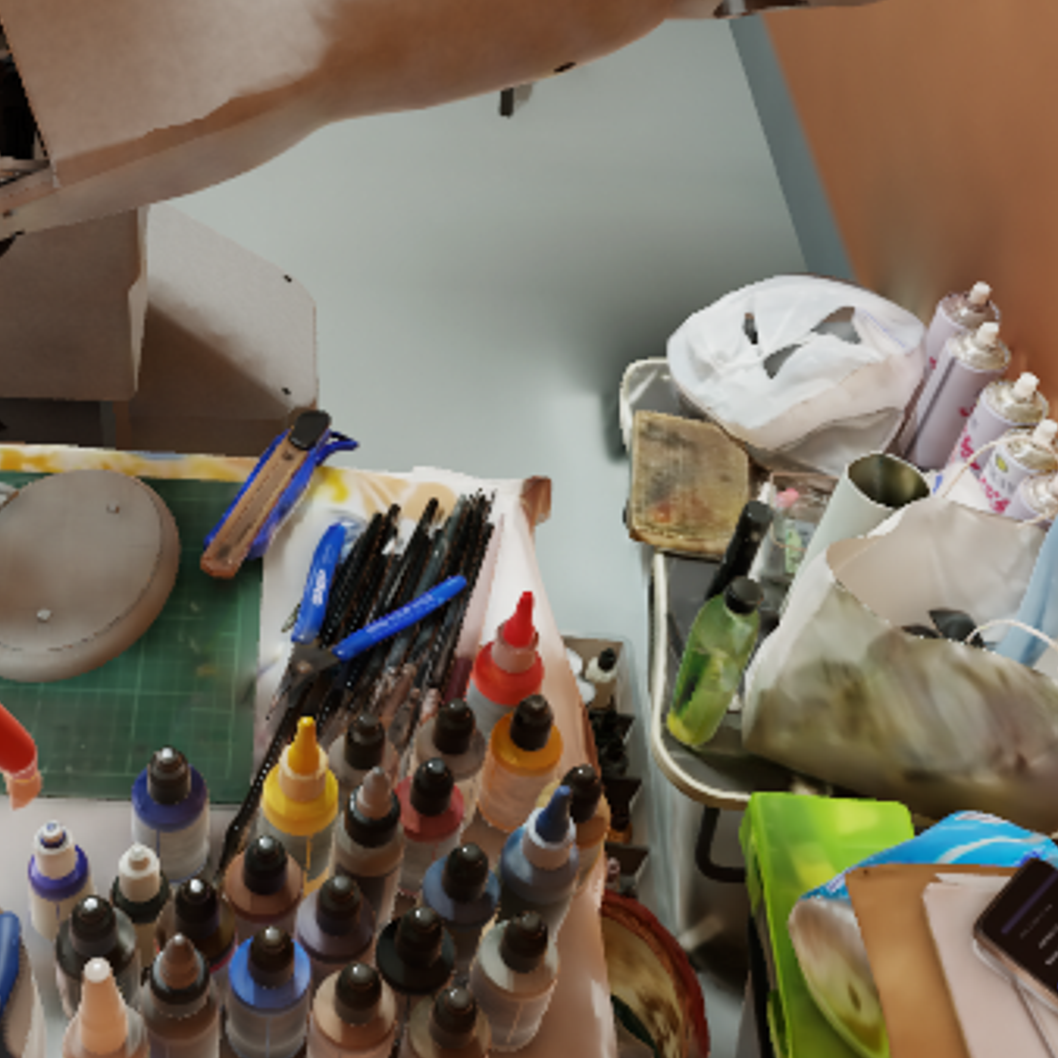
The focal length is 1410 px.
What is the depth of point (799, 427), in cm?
149.9
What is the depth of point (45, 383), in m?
1.144
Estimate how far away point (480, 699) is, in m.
0.683
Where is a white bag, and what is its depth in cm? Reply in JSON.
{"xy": [968, 649], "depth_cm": 110.4}
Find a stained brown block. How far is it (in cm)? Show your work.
Location: (696, 464)
Edges: (629, 479), (748, 485)
Apparent size = √((748 − 629)² + (485 − 479)²) = 119 px
Physical size ≈ 12.8 cm
Depth = focal length × physical size / apparent size = 1410 × 12.8 / 119 = 151.7 cm
